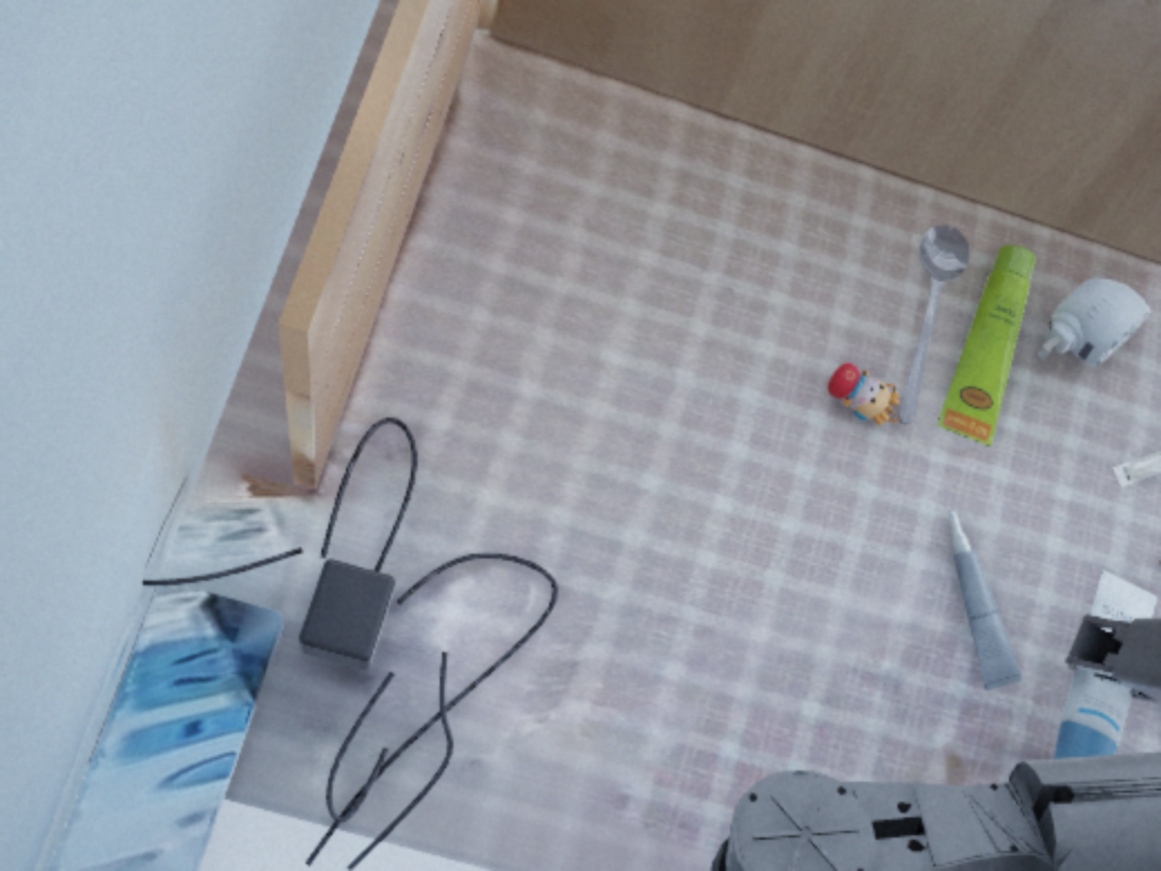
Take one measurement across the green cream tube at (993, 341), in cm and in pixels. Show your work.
Physical size ~ 12.6 cm
Edges: (963, 435), (1016, 275)
Apparent size = sqrt((1016 - 963)**2 + (435 - 275)**2) = 169 px
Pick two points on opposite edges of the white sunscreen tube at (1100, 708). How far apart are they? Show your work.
Physical size ~ 4.0 cm
Edges: (1067, 696), (1125, 717)
Apparent size = sqrt((1125 - 1067)**2 + (717 - 696)**2) = 62 px
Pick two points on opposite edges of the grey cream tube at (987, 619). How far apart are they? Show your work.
Physical size ~ 9.5 cm
Edges: (970, 549), (1004, 685)
Apparent size = sqrt((1004 - 970)**2 + (685 - 549)**2) = 140 px
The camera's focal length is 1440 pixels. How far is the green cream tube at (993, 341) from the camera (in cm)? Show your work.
Depth = focal length * physical size / apparent size = 1440 * 12.6 / 169 = 107.4 cm
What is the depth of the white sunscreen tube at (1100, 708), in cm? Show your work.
Depth = focal length * physical size / apparent size = 1440 * 4.0 / 62 = 92.9 cm
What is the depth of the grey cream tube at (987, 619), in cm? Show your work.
Depth = focal length * physical size / apparent size = 1440 * 9.5 / 140 = 97.7 cm
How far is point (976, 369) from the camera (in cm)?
104.8
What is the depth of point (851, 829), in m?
0.583
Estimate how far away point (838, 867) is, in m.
0.570
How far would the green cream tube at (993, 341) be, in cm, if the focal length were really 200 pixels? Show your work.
Depth = focal length * physical size / apparent size = 200 * 12.6 / 169 = 14.9 cm
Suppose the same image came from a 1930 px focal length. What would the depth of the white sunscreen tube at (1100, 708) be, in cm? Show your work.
Depth = focal length * physical size / apparent size = 1930 * 4.0 / 62 = 124.5 cm
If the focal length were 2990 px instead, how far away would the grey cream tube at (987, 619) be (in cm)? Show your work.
Depth = focal length * physical size / apparent size = 2990 * 9.5 / 140 = 202.9 cm
